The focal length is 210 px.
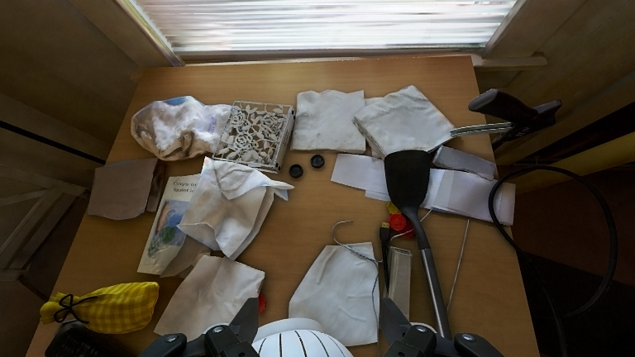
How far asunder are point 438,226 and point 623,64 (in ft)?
2.437

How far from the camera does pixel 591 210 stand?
1.060 m

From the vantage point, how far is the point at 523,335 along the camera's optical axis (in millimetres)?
340

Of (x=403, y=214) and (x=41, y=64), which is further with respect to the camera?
(x=41, y=64)

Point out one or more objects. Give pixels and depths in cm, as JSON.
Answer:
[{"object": "white tissue", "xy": [325, 295], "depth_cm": 38.3}, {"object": "openwork rectangular holder", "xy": [284, 133], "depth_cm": 46.7}, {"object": "yellow sack", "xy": [136, 302], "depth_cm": 36.2}]

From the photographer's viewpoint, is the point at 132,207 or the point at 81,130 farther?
the point at 81,130

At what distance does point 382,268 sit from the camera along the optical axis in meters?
0.392

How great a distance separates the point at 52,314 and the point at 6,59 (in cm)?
90.0

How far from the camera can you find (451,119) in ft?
1.567

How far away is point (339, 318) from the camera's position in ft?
1.214

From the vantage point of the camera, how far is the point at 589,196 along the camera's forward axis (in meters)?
1.082

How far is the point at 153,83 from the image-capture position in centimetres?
60.8

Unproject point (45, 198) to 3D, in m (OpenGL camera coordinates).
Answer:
(-0.965, -0.072, -0.752)

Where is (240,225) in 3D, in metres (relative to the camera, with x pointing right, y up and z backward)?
(-0.158, -0.095, -0.434)

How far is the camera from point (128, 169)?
512 mm

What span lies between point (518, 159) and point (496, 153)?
0.417 ft

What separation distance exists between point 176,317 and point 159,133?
0.381 meters

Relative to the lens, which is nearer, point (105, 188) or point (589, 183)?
point (589, 183)
